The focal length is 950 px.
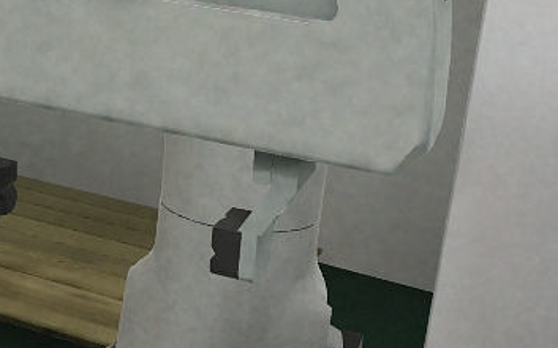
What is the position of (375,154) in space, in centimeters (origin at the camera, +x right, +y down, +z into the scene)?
(2.6, -0.5, 25.7)

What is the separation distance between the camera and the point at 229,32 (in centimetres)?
25.8

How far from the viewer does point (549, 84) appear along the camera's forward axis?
1.908 meters

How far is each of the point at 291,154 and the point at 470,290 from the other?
1843mm

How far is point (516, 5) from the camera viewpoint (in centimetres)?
190.0

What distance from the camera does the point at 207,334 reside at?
61.5cm

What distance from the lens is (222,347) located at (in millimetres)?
615

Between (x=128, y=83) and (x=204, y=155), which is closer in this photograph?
(x=128, y=83)

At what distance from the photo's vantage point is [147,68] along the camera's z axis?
269mm

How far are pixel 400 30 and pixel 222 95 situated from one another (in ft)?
0.175

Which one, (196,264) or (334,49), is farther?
(196,264)

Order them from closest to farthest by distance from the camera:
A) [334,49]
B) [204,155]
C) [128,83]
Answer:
[334,49]
[128,83]
[204,155]

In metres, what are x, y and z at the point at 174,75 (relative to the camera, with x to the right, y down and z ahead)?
(-0.029, -0.028, 0.267)

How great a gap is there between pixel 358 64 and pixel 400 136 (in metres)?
0.022

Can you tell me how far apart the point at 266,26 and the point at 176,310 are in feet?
1.294

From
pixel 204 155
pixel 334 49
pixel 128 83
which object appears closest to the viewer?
pixel 334 49

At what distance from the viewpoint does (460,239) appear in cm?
203.0

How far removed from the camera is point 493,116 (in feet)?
6.420

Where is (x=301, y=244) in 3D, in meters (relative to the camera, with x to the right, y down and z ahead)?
(0.014, 0.046, 0.623)

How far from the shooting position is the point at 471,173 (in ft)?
6.544

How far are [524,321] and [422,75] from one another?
6.124 ft

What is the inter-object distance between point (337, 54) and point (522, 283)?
184.0cm
